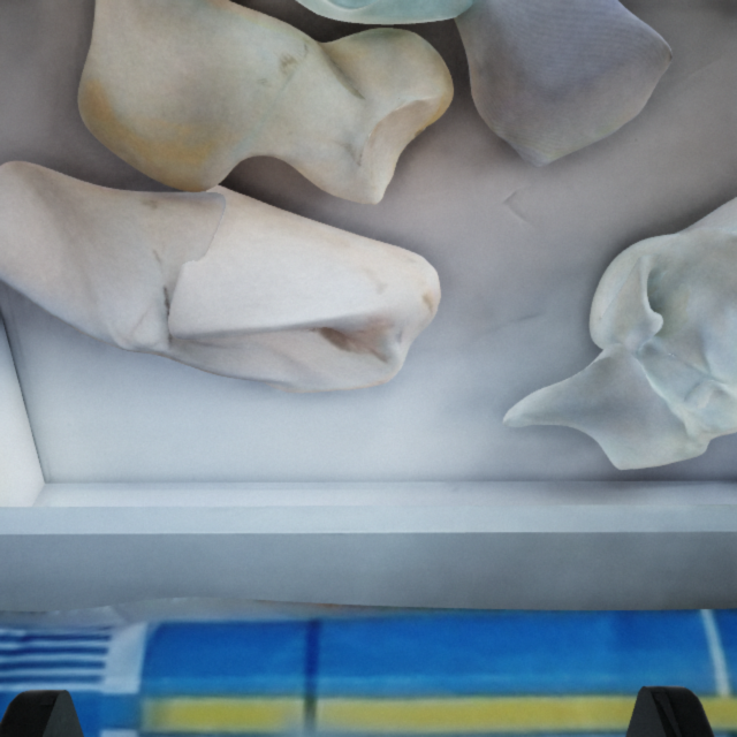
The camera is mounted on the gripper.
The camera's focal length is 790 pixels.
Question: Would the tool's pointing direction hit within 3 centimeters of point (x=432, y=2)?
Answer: no

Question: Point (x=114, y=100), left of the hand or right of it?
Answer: left

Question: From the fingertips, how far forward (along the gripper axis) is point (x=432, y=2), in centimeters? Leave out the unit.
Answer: 21.9

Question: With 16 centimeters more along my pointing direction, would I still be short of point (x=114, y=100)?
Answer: yes

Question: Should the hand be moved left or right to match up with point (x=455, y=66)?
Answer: right

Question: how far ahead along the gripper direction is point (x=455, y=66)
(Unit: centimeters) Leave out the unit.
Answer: 26.5

